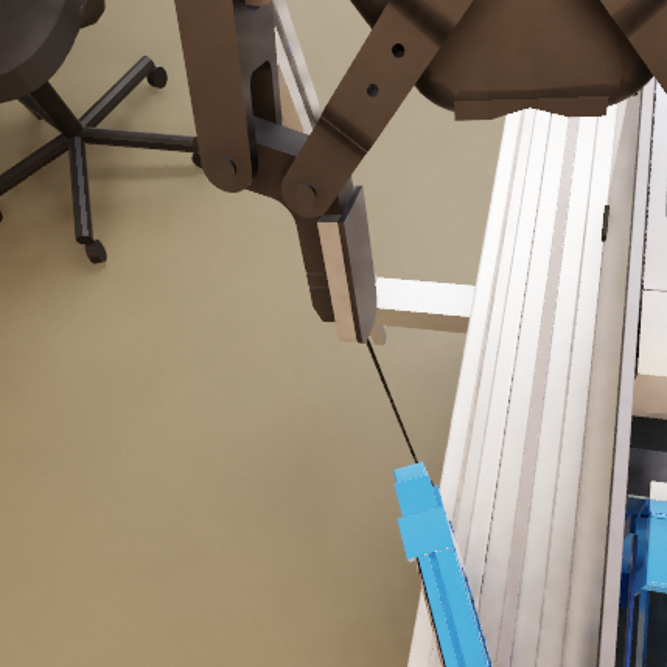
From where the picture was taken, pixel column 286, row 274 is about 1.6 metres away.
The distance between the lens and the drive caddy at column 417, row 530 is 0.3 metres.
Along the camera's viewing axis, pixel column 409, row 386 is 1.4 metres out.
